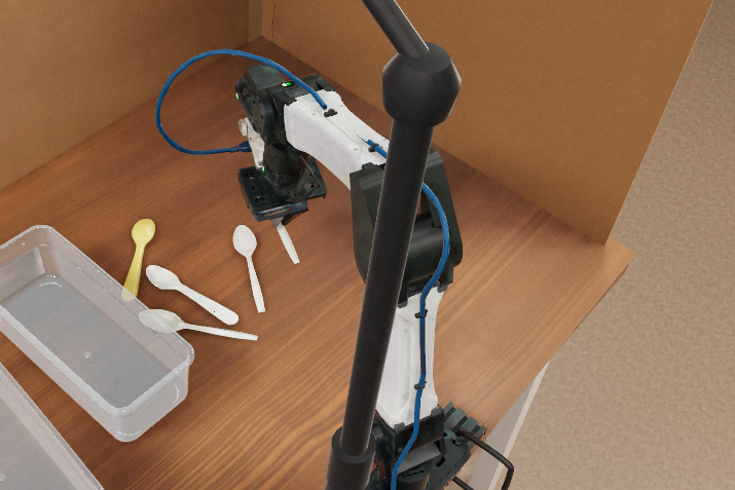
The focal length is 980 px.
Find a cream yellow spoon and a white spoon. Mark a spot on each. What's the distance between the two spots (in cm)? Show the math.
Cream yellow spoon: pixel (139, 232), depth ≈ 145.7 cm
White spoon: pixel (157, 272), depth ≈ 142.1 cm
Gap across the image ≈ 6.9 cm
Depth gap = 145.7 - 142.1 = 3.6 cm
Total distance = √(gap across the image² + depth gap²) = √(6.9² + 3.6²) = 7.8 cm
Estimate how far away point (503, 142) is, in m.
1.557
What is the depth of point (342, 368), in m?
1.354
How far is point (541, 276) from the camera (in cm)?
149.5
